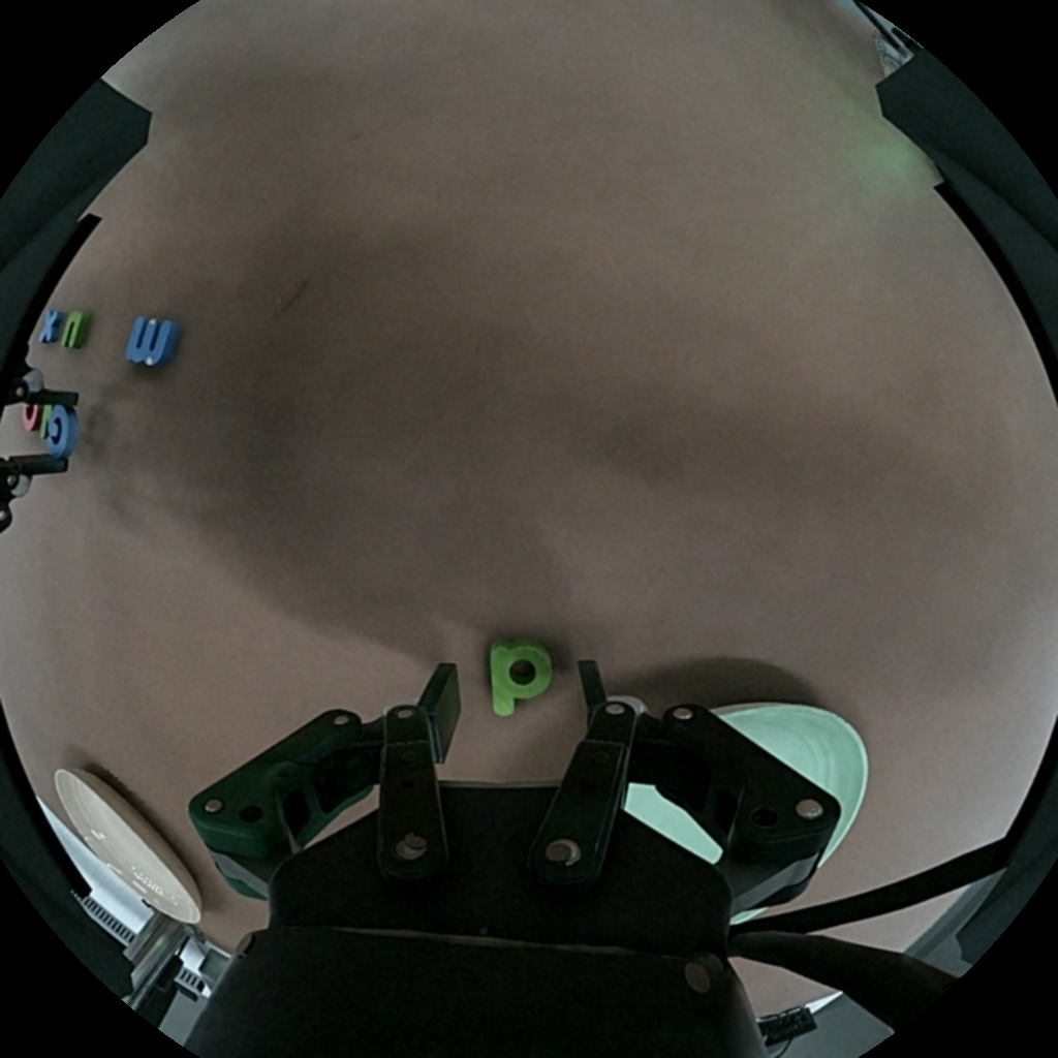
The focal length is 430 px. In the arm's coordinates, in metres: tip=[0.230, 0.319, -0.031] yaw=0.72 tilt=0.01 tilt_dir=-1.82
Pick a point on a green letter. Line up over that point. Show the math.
Green letter: at (505, 653)
Where the gripper would land: (521, 667)
Error right in the image ≈ -0.006 m
Error up in the image ≈ 0.010 m
Image right, in the arm's axes = (cos(yaw), sin(yaw)) = (cos(0.72), sin(0.72)) = (0.752, 0.659)
Image up, in the arm's axes = (-sin(yaw), cos(yaw)) = (-0.659, 0.752)
Move = error right × image right + error up × image up = -0.006 × (0.752, 0.659) + 0.010 × (-0.659, 0.752) = (-0.011, 0.004) m
Target = tip + move = (0.230, 0.319) + (-0.011, 0.004) = (0.219, 0.323) m
Length of the move = √((-0.011)² + 0.004²) = 0.012 m
Already lined up (within 0.02 m)? 0.012 < 0.02, so yes
